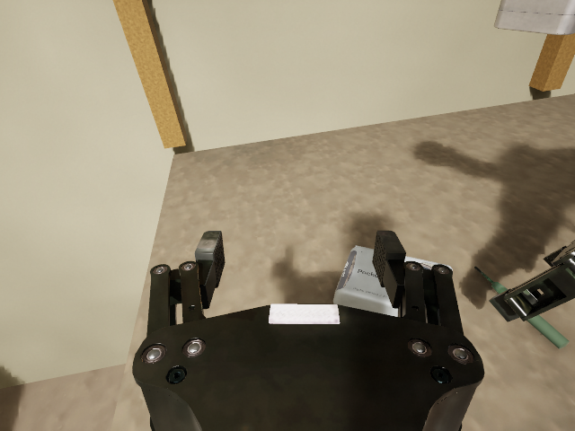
The green screwdriver at (540, 322) vs point (373, 363): is the first one nearer the camera? (yes/no)

No

Point (442, 5) to the green screwdriver at (540, 322), how far in centimeters? Tell me briefly.

Roughly 56.9 cm in a straight line.

How far does point (193, 58) sit from point (458, 408) in centimeters? Tell me briefly.

62.4 cm

